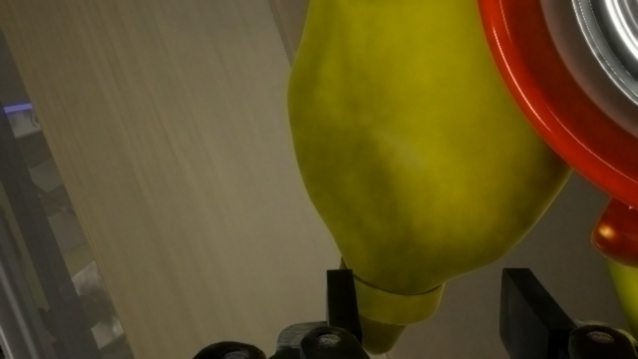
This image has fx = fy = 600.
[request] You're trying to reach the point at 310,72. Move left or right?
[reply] Left
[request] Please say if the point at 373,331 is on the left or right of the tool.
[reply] Left
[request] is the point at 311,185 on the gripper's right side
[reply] No
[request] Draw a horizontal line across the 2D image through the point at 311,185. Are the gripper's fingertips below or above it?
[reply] Below
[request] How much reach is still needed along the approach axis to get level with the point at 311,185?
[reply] 1.6 cm
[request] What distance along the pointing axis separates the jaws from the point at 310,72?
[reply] 1.2 cm
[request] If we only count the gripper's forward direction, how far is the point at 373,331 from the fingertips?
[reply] 1.7 cm
